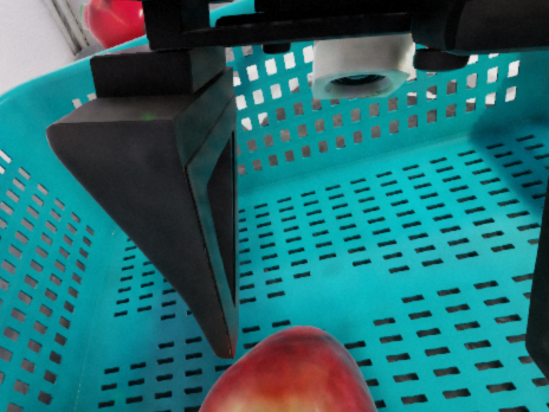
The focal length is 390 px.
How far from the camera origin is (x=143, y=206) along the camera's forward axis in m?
0.064

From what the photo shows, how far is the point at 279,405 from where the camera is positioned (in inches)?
4.23

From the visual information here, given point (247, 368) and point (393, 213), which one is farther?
point (393, 213)

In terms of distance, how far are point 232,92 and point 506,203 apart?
0.175 meters

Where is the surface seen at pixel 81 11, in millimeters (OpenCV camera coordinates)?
(-269, -265, 541)

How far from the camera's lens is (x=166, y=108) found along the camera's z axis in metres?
0.062

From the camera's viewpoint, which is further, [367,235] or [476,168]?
[476,168]

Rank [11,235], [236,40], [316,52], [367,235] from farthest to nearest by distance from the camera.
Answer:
[367,235], [11,235], [316,52], [236,40]

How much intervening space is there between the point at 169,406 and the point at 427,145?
0.706 ft

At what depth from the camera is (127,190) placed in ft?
0.201

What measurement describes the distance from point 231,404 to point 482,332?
0.116 metres

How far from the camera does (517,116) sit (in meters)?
0.268

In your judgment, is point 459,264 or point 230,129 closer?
point 230,129

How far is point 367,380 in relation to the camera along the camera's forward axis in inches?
6.54

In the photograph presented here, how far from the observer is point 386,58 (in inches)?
5.90

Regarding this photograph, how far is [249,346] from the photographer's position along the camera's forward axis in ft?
0.621

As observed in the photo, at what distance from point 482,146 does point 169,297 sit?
0.203 meters

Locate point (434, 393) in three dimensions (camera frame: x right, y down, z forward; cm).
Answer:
(6.1, 7.4, 15.8)

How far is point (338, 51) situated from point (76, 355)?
188 millimetres

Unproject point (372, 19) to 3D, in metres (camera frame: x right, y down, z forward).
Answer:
(0.014, -0.028, 0.068)

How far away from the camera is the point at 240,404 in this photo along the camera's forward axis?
110 mm

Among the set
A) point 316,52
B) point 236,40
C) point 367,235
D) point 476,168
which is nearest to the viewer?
point 236,40

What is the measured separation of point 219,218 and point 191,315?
0.115 m
